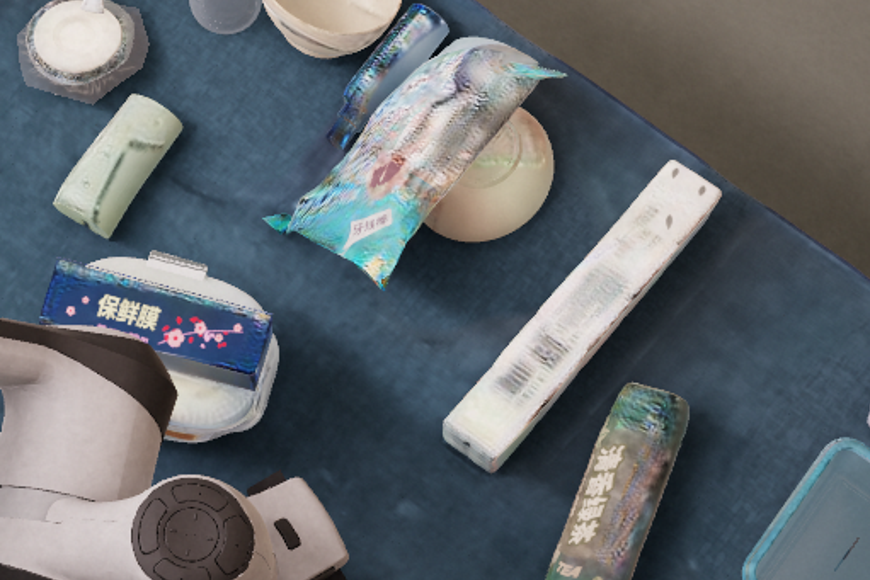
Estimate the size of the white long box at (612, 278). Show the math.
Actual size ≈ 27.6 cm
Edges: (463, 454), (699, 177)
Size in pixels = √((699 - 463)² + (454 - 177)²) = 364 px
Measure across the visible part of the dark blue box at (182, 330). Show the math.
Actual size ≈ 16.3 cm
Edges: (45, 294), (267, 353)
Size in pixels = √((267 - 45)² + (353 - 294)²) = 230 px
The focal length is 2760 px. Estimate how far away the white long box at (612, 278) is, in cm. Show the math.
Distance = focal length × actual size / size in pixels = 2760 × 27.6 / 364 = 209.3 cm
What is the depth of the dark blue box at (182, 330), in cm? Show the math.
Distance = focal length × actual size / size in pixels = 2760 × 16.3 / 230 = 195.6 cm
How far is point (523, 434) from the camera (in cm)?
207.4
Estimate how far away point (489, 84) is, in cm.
206.3
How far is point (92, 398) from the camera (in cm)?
165.3
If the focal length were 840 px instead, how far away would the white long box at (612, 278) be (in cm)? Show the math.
Distance = focal length × actual size / size in pixels = 840 × 27.6 / 364 = 63.7 cm
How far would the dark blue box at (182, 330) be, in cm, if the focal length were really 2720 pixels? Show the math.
Distance = focal length × actual size / size in pixels = 2720 × 16.3 / 230 = 192.8 cm
